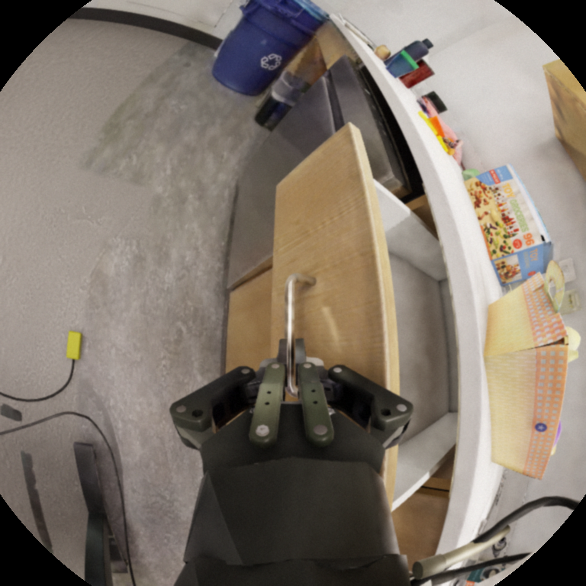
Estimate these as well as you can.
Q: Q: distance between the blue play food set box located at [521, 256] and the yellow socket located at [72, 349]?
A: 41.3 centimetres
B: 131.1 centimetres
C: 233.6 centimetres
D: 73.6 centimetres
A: B
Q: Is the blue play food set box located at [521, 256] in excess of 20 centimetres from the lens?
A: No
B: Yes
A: B
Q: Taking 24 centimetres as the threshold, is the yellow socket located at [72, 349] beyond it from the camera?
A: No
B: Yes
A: B
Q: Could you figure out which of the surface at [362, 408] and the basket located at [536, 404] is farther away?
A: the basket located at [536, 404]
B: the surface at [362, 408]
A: A
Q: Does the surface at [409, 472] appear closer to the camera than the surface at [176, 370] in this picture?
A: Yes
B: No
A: A
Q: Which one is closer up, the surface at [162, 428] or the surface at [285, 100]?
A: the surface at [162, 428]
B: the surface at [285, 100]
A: A
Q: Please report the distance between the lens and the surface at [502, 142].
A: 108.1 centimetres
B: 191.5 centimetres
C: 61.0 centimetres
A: C
